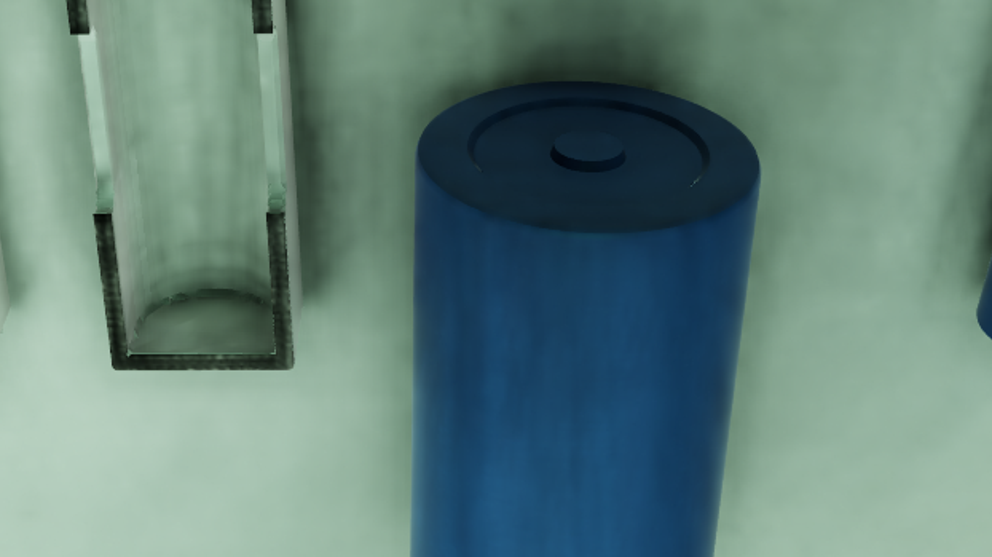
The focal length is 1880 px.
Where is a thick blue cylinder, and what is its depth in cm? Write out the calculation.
Position in the image: (531, 364)
Edges: (411, 399), (731, 404)
Span in pixels = √((731 − 411)² + (404 − 399)²) = 320 px
Real span ≈ 3.1 cm
Depth = focal length × real span ÷ span in pixels = 1880 × 3.1 ÷ 320 = 18.2 cm
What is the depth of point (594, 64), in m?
0.189
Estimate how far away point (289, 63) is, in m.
0.189
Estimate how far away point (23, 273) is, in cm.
20.2
